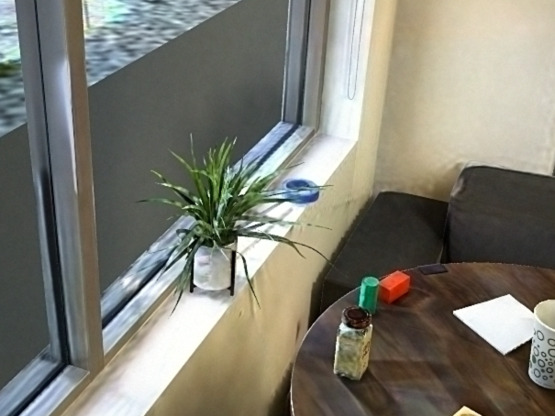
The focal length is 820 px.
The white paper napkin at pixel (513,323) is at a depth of 1.37 metres.
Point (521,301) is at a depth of 1.44 metres.
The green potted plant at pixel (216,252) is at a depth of 1.68 metres.
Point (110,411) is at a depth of 1.43 metres.
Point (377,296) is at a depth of 1.42 metres.
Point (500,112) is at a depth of 2.62 metres.
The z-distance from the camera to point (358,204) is 2.74 metres.
